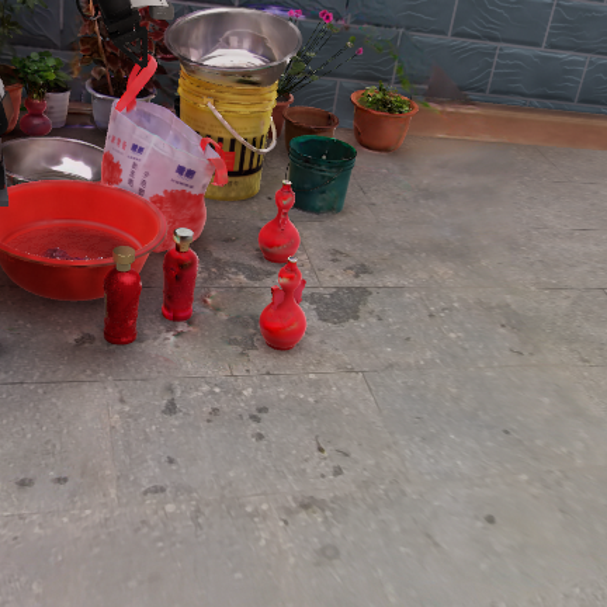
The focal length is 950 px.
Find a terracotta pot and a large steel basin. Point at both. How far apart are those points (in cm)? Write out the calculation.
Terracotta pot: pixel (381, 121), depth ≈ 349.2 cm
Large steel basin: pixel (242, 58), depth ≈ 302.9 cm
Gap in the image plane ≈ 44.6 cm
Depth gap = 349.2 - 302.9 = 46.3 cm
Distance = sqrt(gap in the image plane^2 + depth gap^2) = sqrt(44.6^2 + 46.3^2) = 64.3 cm
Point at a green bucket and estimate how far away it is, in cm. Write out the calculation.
Pixel: (326, 183)
Opposite edges: (289, 172), (349, 178)
Apparent size = sqrt((349 - 289)^2 + (178 - 172)^2) = 60 px
Physical size ≈ 19.0 cm
Depth = focal length * physical size / apparent size = 950 * 19.0 / 60 = 300.8 cm
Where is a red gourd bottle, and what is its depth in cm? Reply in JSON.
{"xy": [284, 318], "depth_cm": 228.3}
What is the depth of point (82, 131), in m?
3.236
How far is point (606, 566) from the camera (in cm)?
190.0
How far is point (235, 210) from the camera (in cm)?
294.7
